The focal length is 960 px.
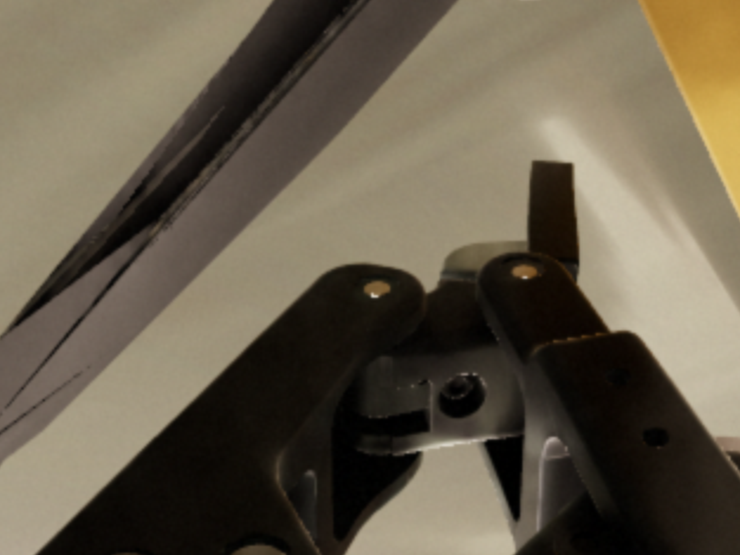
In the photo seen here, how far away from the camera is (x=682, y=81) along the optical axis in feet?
0.499

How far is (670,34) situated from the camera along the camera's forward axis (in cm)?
14.0

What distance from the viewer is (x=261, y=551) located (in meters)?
0.085

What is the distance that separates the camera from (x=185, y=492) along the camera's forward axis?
0.091 meters

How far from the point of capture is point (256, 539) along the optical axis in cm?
8.6

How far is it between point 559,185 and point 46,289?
11.8 centimetres

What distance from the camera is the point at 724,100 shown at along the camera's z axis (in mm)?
159

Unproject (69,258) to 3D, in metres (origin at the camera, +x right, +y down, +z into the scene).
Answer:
(-0.012, -0.001, 0.044)

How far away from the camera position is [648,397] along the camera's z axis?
9.2 cm

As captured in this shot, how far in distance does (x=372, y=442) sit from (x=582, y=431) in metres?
0.042

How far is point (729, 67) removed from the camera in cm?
15.0

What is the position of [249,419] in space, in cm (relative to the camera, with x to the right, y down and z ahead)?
(-1.1, 1.3, 10.0)

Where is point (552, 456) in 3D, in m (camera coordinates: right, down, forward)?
(0.020, 0.019, 0.103)

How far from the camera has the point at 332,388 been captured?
106 mm
